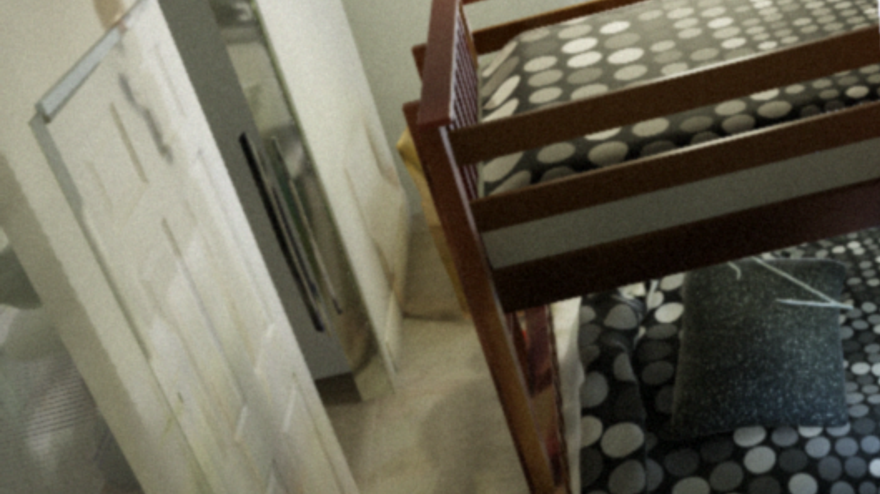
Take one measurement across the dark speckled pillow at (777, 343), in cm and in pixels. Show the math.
Physical span ≈ 41.1 cm
Opposite edges: (680, 351), (841, 338)
Apparent span = √((841 − 680)² + (351 − 338)²) = 162 px
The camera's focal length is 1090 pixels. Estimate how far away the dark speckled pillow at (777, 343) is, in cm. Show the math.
Distance = focal length × physical span ÷ apparent span = 1090 × 41.1 ÷ 162 = 276.5 cm
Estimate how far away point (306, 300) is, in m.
4.20
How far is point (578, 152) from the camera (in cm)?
216.9
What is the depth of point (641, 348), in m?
3.03
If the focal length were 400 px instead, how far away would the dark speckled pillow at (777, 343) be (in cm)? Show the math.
Distance = focal length × physical span ÷ apparent span = 400 × 41.1 ÷ 162 = 101.5 cm
